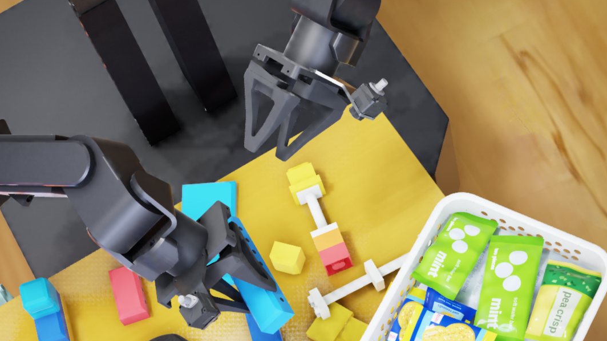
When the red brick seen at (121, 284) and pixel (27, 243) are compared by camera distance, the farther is pixel (27, 243).
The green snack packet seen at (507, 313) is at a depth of 1.6 m.
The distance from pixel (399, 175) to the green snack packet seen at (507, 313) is 0.3 m.
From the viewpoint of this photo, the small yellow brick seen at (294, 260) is 1.7 m away.
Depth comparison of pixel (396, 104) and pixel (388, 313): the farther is pixel (396, 104).
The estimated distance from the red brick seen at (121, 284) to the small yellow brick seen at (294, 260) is 0.2 m.
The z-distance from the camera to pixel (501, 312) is 1.6 m.
